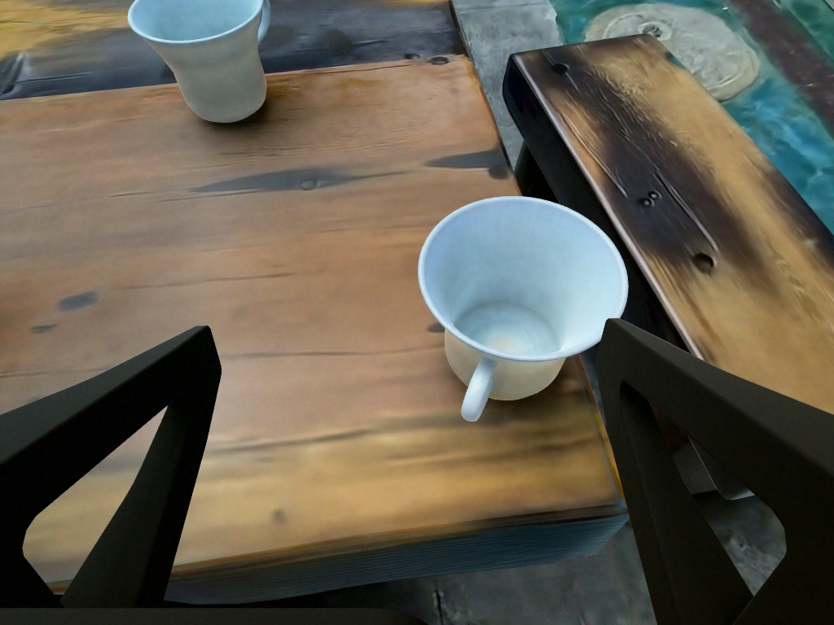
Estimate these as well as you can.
How far do the fingertips need to slide left or right to match up with the spot at (142, 34) (centimeters)? A rough figure will do. Say it as you would aloud. -> Seventeen centimetres to the left.
From the tips of the fingers, how far is it to the white cup at (558, 303) (centimeters)? A rough figure will do. Say it as you would aloud. -> Sixteen centimetres.
Fingers closer to the spot at (217, 27) or the spot at (229, 538)? -> The spot at (229, 538).
Measured only along the gripper's pointing direction, how far away from the fingertips is the spot at (142, 34) (centimeters)? A rough figure will do. Say it as you would aloud. -> Twenty-eight centimetres.
